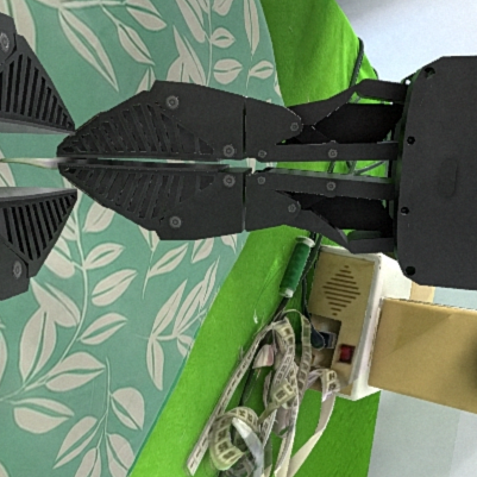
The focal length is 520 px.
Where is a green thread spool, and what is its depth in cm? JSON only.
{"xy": [293, 270], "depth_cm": 54.7}
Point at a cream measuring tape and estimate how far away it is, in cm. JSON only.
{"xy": [252, 430], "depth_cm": 48.0}
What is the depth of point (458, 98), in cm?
17.4
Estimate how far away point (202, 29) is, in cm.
37.0
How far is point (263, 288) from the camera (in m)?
0.520
